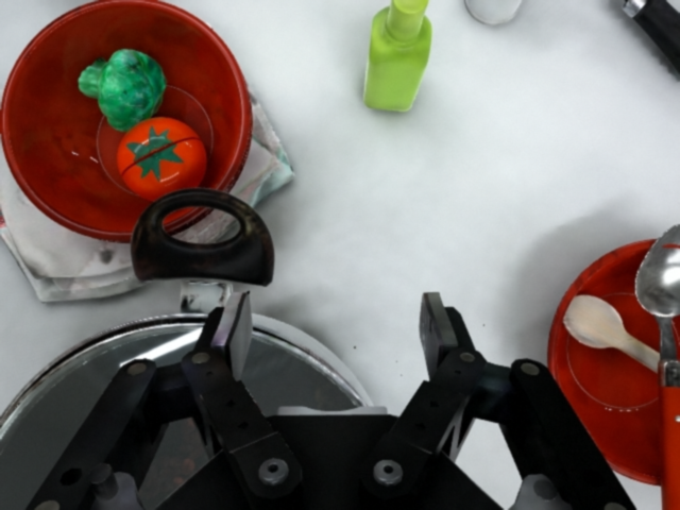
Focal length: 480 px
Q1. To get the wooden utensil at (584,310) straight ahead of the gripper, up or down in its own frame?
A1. down

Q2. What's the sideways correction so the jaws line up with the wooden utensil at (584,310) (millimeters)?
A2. right by 180 millimeters

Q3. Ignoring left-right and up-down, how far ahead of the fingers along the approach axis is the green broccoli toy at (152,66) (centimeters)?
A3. 18.1 centimeters

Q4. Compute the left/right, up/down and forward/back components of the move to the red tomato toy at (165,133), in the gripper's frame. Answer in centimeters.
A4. left by 11.5 centimeters, up by 3.7 centimeters, forward by 14.8 centimeters

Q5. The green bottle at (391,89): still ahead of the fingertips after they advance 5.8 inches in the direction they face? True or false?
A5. true

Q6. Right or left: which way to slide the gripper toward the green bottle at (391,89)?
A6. right

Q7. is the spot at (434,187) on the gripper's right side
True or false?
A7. true

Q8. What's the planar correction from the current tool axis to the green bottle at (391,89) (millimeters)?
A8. right by 39 millimeters, up by 59 millimeters

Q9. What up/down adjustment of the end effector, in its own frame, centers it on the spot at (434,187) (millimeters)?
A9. down by 15 millimeters

